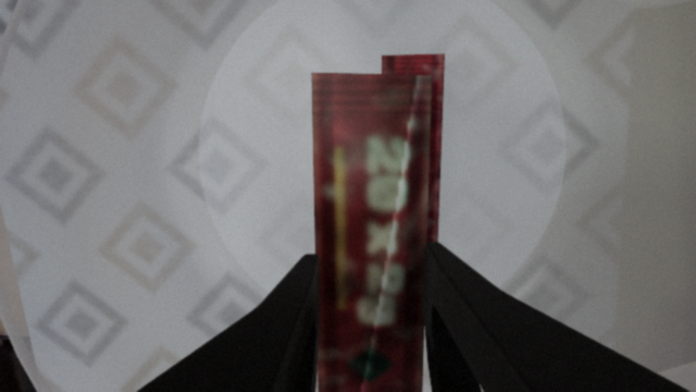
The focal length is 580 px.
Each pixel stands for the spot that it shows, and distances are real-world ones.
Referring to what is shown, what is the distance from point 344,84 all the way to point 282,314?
0.159 ft

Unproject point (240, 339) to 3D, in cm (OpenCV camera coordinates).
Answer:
(-1.5, 2.0, 8.2)

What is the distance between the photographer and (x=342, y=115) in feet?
0.387

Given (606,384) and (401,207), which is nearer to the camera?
(606,384)

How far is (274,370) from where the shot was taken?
0.072 meters

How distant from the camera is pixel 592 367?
6.7 cm

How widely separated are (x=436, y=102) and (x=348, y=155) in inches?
5.39

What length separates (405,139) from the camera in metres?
0.119

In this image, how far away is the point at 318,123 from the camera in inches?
4.67

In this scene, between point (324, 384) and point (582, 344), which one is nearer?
point (582, 344)

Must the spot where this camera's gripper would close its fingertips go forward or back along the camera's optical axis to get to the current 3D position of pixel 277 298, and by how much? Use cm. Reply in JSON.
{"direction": "back", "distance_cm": 3.3}

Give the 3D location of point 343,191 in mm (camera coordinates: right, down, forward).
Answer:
(-1, -1, 122)

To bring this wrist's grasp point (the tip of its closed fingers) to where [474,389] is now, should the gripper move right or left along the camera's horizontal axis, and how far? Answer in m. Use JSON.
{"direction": "right", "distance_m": 0.019}

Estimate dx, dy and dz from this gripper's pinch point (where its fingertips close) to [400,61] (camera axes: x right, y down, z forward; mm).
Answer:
(17, -73, 113)

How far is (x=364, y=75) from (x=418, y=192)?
0.027 m

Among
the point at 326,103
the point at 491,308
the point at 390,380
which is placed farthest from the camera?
the point at 390,380

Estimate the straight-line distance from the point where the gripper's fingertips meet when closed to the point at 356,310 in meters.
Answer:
0.010

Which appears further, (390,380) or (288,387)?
(390,380)

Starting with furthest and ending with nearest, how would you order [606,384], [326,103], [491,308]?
[326,103], [491,308], [606,384]

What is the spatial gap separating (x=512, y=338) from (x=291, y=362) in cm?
3.2

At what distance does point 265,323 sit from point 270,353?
0.034 feet

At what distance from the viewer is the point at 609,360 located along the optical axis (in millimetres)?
69

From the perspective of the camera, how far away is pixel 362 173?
121 millimetres

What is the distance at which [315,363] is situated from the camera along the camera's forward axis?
12.1 cm

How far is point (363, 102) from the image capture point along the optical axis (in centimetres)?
11.7

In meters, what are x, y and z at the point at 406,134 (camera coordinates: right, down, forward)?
(0.012, -0.013, 0.119)
